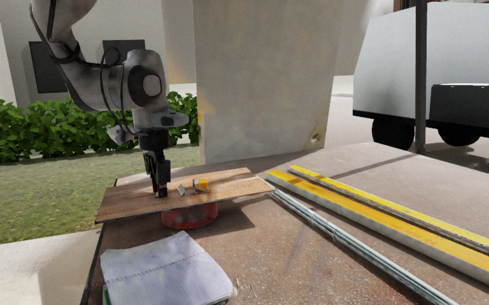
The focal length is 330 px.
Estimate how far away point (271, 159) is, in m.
1.503
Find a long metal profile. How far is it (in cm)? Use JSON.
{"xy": [325, 227], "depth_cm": 80.3}
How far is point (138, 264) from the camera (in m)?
0.678
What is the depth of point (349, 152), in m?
1.539
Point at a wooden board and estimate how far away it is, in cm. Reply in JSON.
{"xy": [137, 201], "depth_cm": 82.9}
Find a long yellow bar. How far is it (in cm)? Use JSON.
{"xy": [465, 264], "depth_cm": 60.5}
